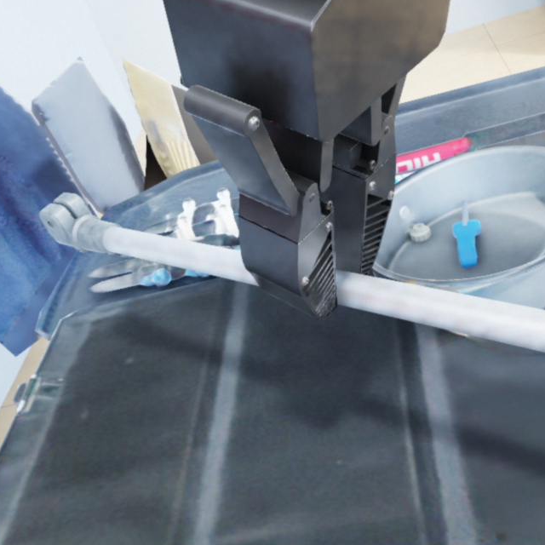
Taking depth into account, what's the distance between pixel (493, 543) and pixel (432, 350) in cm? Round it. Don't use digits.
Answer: Fourteen centimetres.
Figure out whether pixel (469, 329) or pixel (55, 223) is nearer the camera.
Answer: Pixel (469, 329).
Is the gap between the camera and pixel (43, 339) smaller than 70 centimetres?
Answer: No.
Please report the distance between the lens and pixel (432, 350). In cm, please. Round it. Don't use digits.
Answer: Forty-six centimetres.
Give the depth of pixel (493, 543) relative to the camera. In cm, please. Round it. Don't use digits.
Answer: Thirty-four centimetres.
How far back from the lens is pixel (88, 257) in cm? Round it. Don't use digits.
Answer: Ninety-five centimetres.
